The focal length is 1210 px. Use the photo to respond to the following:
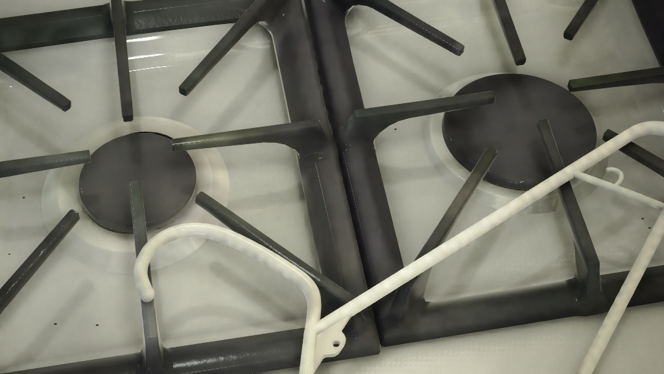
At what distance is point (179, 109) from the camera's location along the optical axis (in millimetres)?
735

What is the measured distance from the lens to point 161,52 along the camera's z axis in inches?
29.73

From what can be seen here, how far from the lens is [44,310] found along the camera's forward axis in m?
0.654

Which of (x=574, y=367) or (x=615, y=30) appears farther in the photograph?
(x=615, y=30)

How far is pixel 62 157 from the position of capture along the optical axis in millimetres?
658

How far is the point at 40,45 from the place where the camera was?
0.745 meters

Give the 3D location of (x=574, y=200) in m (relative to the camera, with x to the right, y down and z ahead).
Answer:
(0.128, 0.007, 0.644)

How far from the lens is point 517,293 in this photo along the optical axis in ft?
2.095

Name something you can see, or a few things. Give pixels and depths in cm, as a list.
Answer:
- burner grate [336, 223]: 66.0 cm
- white hanger [310, 360]: 58.1 cm

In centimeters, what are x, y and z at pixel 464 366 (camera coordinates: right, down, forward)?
(6.8, 9.2, 62.0)

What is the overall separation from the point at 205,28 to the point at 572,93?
0.229 metres

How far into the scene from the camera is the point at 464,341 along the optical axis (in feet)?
2.061

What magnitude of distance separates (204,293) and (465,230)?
147 millimetres

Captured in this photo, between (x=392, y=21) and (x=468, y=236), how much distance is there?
7.89 inches

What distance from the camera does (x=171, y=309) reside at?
2.149 feet

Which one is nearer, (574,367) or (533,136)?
(574,367)

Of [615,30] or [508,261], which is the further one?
[615,30]

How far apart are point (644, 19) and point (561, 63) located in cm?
5.9
